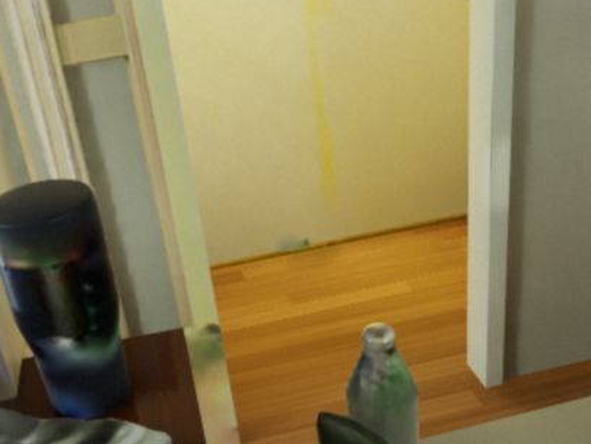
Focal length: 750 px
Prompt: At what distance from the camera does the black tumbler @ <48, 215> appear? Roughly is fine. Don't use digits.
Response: Fifty-three centimetres

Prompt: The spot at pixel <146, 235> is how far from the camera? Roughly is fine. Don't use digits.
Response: One hundred eighty-one centimetres

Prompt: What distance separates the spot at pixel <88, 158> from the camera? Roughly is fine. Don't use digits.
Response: One hundred seventy centimetres

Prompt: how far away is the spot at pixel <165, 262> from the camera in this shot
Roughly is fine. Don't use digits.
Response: One hundred eighty-five centimetres

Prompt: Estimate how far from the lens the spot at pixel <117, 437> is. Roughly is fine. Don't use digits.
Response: Fifty-one centimetres

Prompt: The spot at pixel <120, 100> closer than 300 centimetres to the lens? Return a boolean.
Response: True

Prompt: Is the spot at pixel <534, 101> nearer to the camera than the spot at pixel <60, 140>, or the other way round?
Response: The spot at pixel <60, 140>

